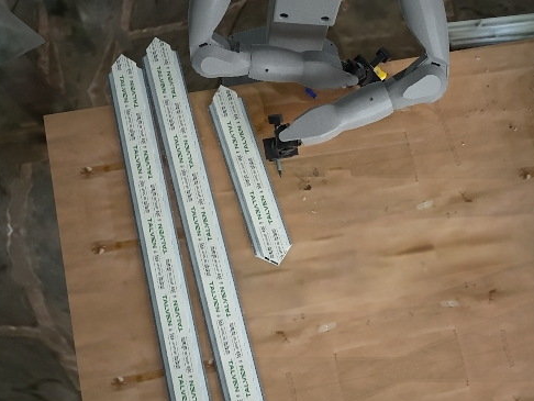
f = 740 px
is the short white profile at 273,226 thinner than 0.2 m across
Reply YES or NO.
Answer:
YES
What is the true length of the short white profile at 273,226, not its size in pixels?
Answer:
0.61 m
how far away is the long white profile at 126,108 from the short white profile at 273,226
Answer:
0.60 m
